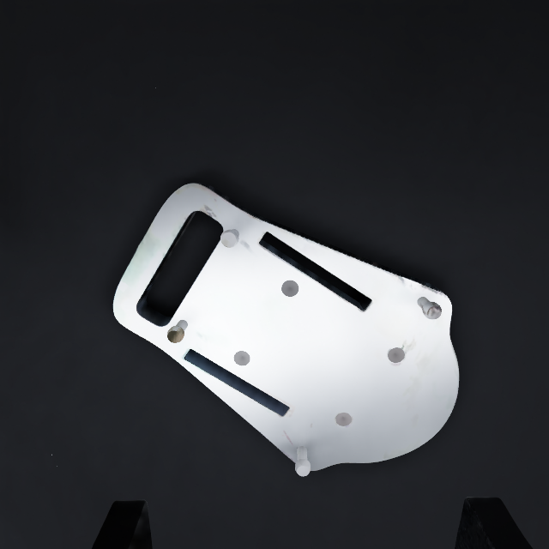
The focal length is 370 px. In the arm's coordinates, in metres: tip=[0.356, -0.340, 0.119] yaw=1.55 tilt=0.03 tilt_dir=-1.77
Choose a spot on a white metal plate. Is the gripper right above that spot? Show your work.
White metal plate: at (392, 396)
Going straight down, the gripper lands at: (292, 286)
Error right in the image ≈ 0.082 m
Error up in the image ≈ -0.091 m
Image right, in the arm's axes = (cos(yaw), sin(yaw)) = (cos(1.55), sin(1.55)) = (0.021, 1.000)
Image up, in the arm's axes = (-sin(yaw), cos(yaw)) = (-1.000, 0.021)
Move = error right * image right + error up * image up = 0.082 * (0.021, 1.000) + (-0.091) * (-1.000, 0.021) = (0.093, 0.080) m
Goal = tip + move = (0.356, -0.340) + (0.093, 0.080) = (0.449, -0.260) m
Distance to move = sqrt(0.093^2 + 0.080^2) = 0.123 m
Lined up (within 0.02 m)? 0.123 >= 0.02, so no
